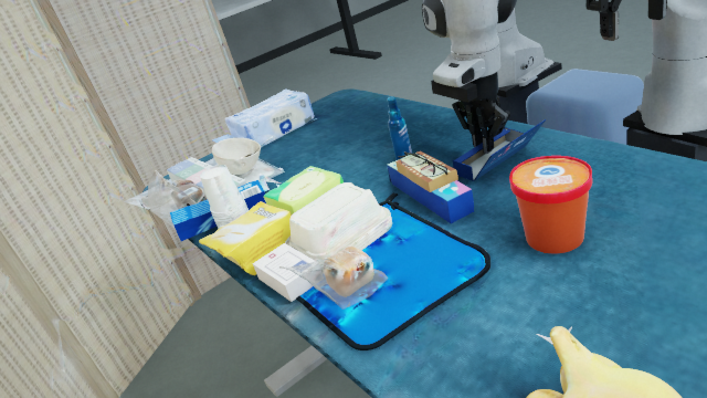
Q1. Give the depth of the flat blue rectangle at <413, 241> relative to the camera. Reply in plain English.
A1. Estimated at 972 millimetres.

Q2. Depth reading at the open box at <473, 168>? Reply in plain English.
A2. 1128 millimetres from the camera.

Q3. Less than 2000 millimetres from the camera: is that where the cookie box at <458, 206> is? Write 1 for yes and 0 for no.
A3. 1

